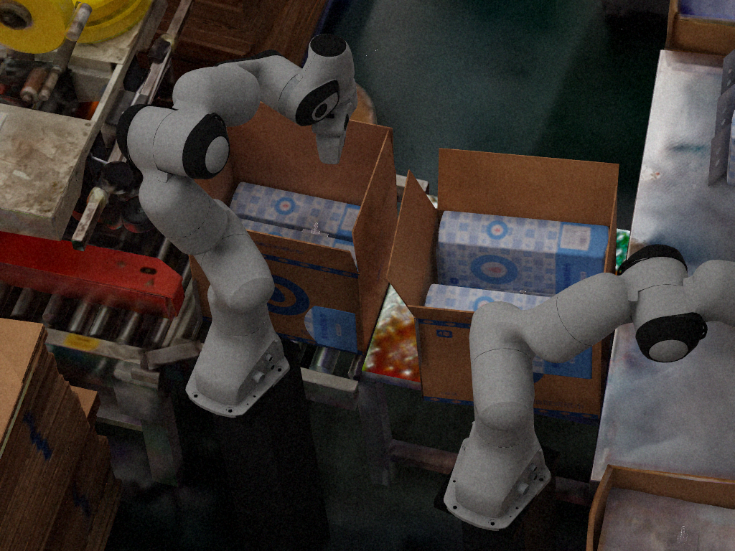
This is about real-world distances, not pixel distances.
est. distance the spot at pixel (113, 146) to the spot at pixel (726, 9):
1.37 meters
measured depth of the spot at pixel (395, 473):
5.21 meters
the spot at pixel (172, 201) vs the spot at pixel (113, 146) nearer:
The spot at pixel (172, 201)
